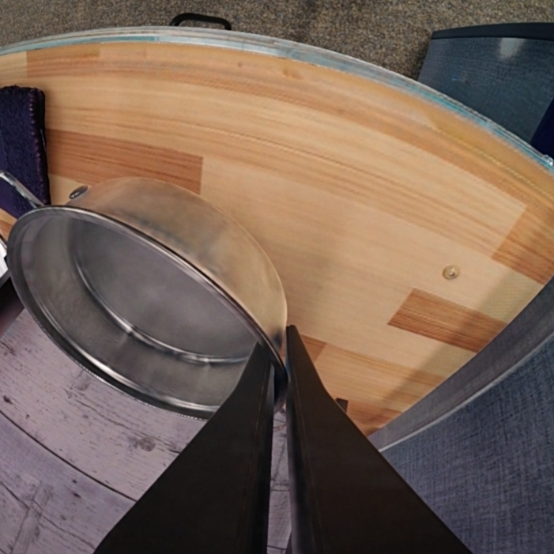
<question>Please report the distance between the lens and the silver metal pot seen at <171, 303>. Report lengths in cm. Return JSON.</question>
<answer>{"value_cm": 10.6}</answer>
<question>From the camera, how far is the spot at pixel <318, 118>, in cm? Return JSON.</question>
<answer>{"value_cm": 9.4}</answer>
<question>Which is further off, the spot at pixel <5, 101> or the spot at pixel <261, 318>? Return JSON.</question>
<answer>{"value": "spot at pixel <5, 101>"}</answer>
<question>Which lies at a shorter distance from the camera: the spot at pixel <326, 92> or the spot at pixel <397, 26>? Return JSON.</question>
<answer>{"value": "spot at pixel <326, 92>"}</answer>
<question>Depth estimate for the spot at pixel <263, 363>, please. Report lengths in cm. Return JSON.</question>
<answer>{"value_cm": 6.7}</answer>
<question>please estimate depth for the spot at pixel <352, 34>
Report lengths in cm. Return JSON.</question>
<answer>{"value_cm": 42.1}</answer>
